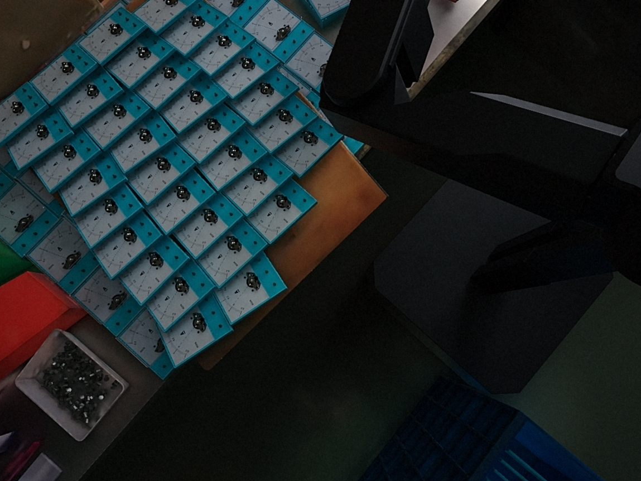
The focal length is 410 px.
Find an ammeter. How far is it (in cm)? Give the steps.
Location: (78, 67)
Endpoints: (40, 94), (87, 54)
Size in pixels = sqrt((87 - 40)^2 + (94 - 54)^2) = 62 px
Actual size: about 11.3 cm
Distance = focal length * actual size / size in pixels = 410 * 11.3 / 62 = 74.7 cm
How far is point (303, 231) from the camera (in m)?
0.75
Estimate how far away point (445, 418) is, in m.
1.18
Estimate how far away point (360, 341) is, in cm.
149.5
